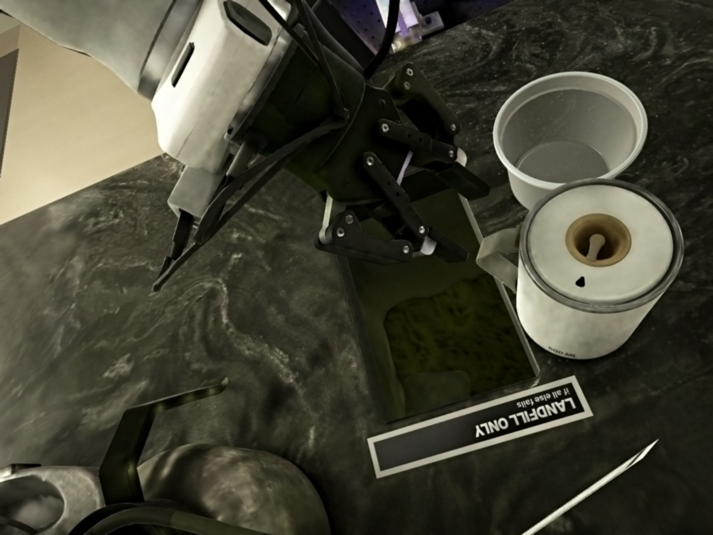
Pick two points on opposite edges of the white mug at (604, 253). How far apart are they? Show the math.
Physical size: about 13.3 cm
Edges: (518, 316), (668, 208)
Size in pixels = sqrt((668 - 518)^2 + (316 - 208)^2) = 185 px
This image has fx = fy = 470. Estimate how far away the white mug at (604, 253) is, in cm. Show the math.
Depth = focal length * physical size / size in pixels = 470 * 13.3 / 185 = 33.8 cm
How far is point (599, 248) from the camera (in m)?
0.29
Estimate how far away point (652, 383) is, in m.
0.37
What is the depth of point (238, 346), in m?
0.49
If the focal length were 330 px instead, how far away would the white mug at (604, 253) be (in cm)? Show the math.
Depth = focal length * physical size / size in pixels = 330 * 13.3 / 185 = 23.7 cm
